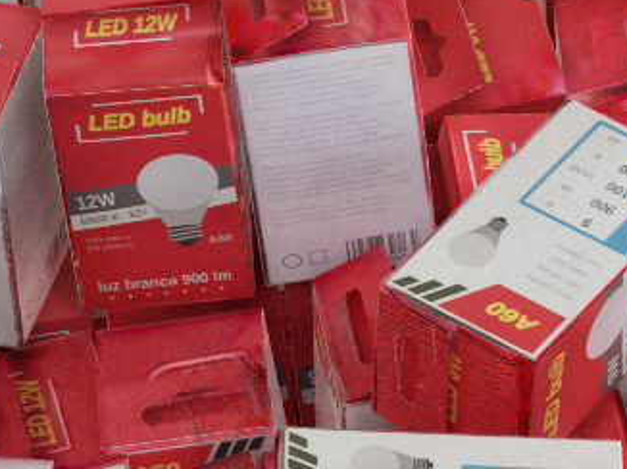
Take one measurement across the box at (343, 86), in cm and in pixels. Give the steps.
Physical size ≈ 6.0 cm
Edge pixels: (234, 102), (417, 76)
Size in pixels = √((417 − 234)² + (102 − 76)²) = 185 px
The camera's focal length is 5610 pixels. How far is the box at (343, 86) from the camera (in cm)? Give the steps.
Depth = focal length × physical size / size in pixels = 5610 × 6.0 / 185 = 181.9 cm
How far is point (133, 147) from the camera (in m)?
1.82
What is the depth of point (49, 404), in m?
1.85
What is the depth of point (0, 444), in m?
1.84
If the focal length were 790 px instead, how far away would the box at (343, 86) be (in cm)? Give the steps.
Depth = focal length × physical size / size in pixels = 790 × 6.0 / 185 = 25.6 cm
